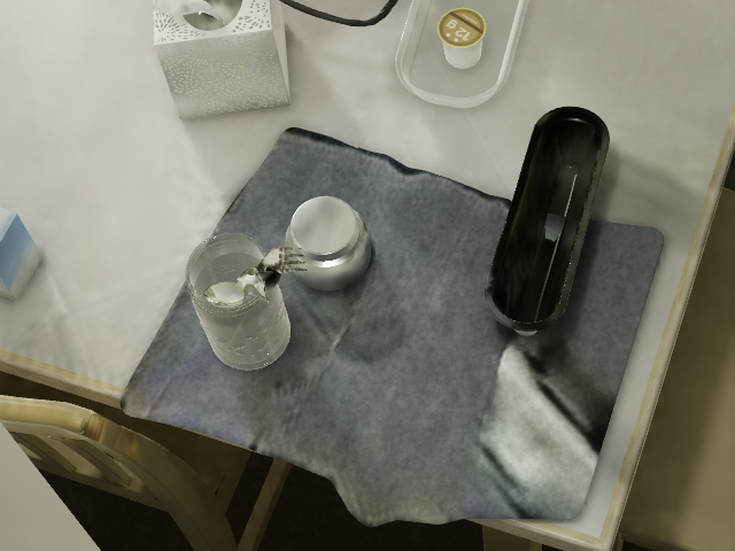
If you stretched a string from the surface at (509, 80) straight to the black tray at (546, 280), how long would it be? 0.23m
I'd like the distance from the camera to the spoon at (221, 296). 1.39m
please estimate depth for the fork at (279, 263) 1.34m
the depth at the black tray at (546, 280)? 1.49m
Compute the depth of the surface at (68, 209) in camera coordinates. 1.58m
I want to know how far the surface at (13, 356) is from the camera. 1.51m
